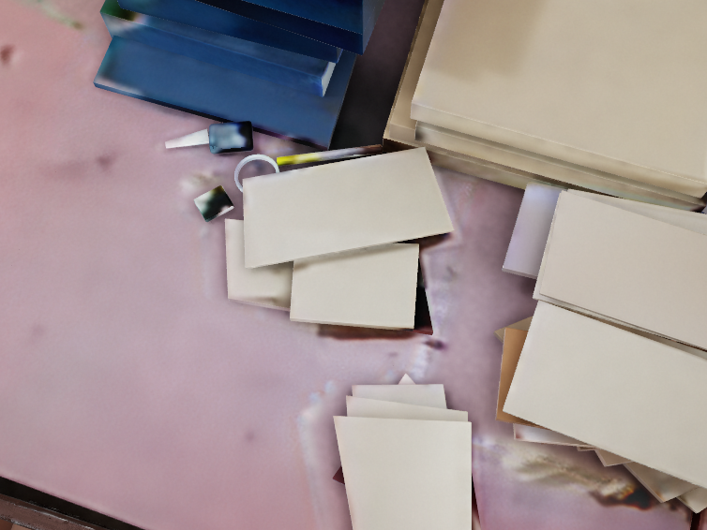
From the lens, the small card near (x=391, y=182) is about 67.8 cm away.
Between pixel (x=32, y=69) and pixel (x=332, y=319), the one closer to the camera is pixel (x=332, y=319).
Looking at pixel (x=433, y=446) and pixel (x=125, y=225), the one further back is pixel (x=125, y=225).
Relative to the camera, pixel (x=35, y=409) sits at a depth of 63.8 cm.
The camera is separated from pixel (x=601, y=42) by 64.8 cm.
